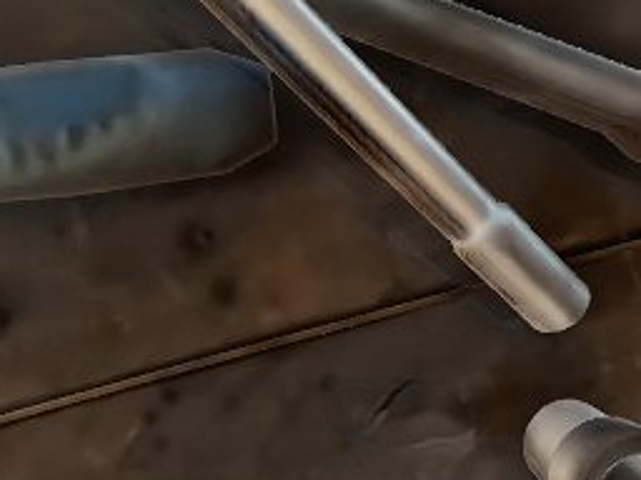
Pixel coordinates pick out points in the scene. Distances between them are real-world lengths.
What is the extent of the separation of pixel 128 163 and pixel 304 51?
5.3cm

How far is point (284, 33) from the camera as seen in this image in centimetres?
10.8

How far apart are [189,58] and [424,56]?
60 mm

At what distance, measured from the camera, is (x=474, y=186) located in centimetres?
12.5

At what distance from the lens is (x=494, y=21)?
0.134 m

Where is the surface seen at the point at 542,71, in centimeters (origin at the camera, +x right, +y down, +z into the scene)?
(5.7, -4.3, 13.3)

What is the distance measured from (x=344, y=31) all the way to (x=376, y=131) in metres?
0.041

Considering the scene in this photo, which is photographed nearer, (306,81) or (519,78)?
(306,81)

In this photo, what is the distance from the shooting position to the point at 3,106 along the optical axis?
0.126 meters

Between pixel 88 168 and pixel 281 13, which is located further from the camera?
pixel 88 168

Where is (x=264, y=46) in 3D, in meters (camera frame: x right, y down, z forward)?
(-0.011, -0.040, 0.111)

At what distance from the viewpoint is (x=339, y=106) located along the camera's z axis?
115 mm

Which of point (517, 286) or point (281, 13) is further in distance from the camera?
point (517, 286)

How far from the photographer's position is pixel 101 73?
12.8cm

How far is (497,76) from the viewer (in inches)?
5.36

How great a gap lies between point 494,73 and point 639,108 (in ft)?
0.122

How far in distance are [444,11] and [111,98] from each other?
84mm

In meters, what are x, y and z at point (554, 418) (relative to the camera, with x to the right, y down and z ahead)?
(0.067, 0.051, 0.144)

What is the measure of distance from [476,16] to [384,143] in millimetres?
47

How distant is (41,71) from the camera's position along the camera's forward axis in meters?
0.130

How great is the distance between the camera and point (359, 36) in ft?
0.466
